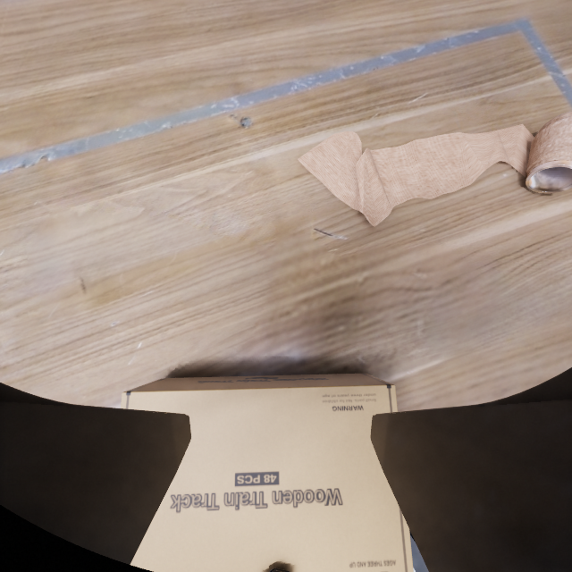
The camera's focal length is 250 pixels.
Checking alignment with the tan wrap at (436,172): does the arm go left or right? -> Right
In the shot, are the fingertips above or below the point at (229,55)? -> Below
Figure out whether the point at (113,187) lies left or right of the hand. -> Left
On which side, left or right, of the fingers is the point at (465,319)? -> Right
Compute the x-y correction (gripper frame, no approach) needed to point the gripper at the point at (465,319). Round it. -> 19 centimeters right and 2 centimeters down
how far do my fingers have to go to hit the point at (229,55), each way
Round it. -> 7 centimeters left, 29 centimeters up and 30 centimeters forward
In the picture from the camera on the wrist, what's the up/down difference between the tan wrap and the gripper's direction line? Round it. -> 14 centimeters up
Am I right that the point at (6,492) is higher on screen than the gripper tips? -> No
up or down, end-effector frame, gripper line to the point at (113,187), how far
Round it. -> 12 centimeters up
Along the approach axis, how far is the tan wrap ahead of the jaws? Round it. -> 24 centimeters
